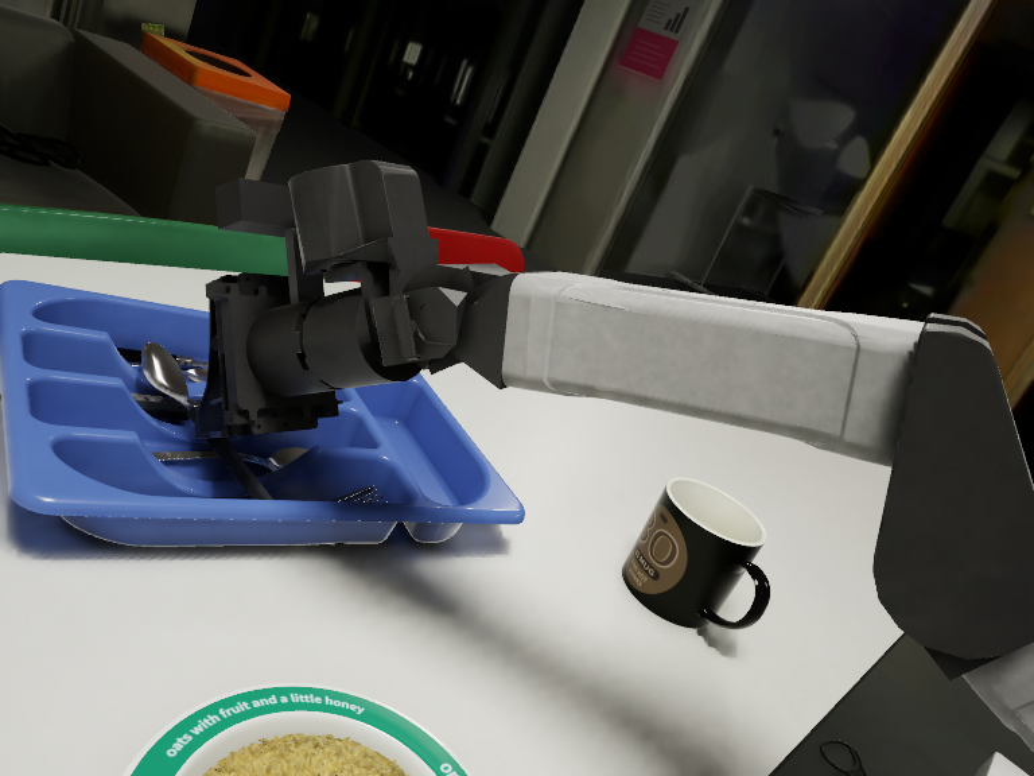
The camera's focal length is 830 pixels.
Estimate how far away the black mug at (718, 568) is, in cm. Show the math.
True size ≈ 11.4 cm
Endpoints: (642, 528), (769, 596)
Size in pixels = √((769 − 642)² + (596 − 528)²) = 144 px
Distance = focal length × true size ÷ size in pixels = 830 × 11.4 ÷ 144 = 65.7 cm
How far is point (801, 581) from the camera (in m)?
0.847
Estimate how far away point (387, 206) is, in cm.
44.1
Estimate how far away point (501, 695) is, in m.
0.520
